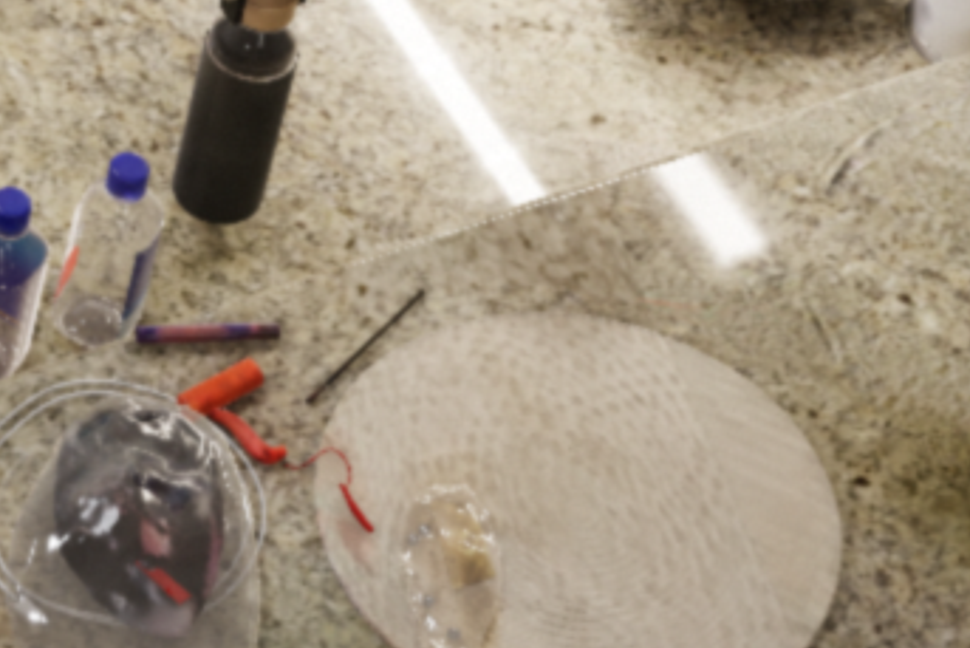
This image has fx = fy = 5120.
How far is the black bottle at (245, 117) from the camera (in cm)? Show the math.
Physical span ≈ 7.2 cm
Edges: (189, 104), (282, 126)
Apparent span = √((282 - 189)² + (126 - 104)²) = 96 px
Depth = focal length × physical span / apparent span = 5120 × 7.2 / 96 = 384.0 cm
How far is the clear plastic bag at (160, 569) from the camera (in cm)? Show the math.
Physical span ≈ 17.6 cm
Edges: (8, 553), (259, 581)
Apparent span = √((259 - 8)² + (581 - 553)²) = 253 px
Depth = focal length × physical span / apparent span = 5120 × 17.6 / 253 = 356.2 cm
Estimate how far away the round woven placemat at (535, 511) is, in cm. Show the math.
Physical span ≈ 38.4 cm
Edges: (322, 440), (831, 609)
Apparent span = √((831 - 322)² + (609 - 440)²) = 536 px
Depth = focal length × physical span / apparent span = 5120 × 38.4 / 536 = 366.8 cm
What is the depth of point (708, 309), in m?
3.830
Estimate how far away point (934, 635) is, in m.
3.679
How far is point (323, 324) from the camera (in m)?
3.754
